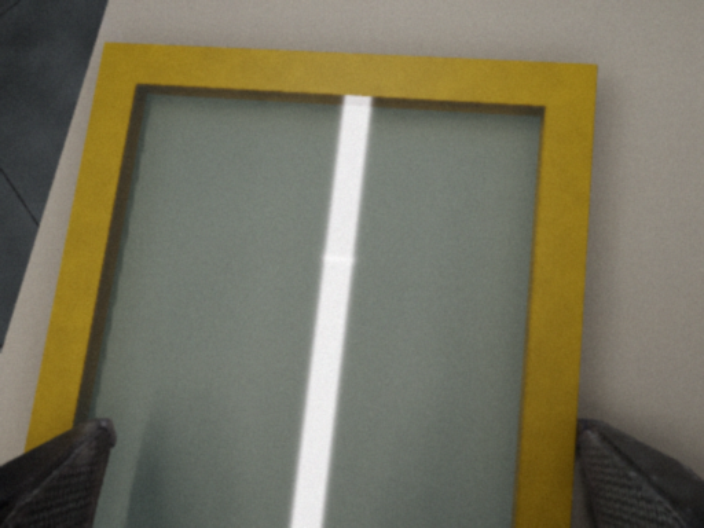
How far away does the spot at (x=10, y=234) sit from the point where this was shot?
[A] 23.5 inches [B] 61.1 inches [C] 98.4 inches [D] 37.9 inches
D
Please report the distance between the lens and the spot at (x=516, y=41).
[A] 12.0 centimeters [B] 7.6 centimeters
A
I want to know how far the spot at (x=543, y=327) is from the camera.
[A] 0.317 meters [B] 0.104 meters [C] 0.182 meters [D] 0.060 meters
B
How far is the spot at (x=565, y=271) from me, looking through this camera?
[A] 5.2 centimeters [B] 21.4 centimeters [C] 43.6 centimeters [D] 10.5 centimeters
D
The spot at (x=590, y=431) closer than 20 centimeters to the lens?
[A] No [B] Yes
B
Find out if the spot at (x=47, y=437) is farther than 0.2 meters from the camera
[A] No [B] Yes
A
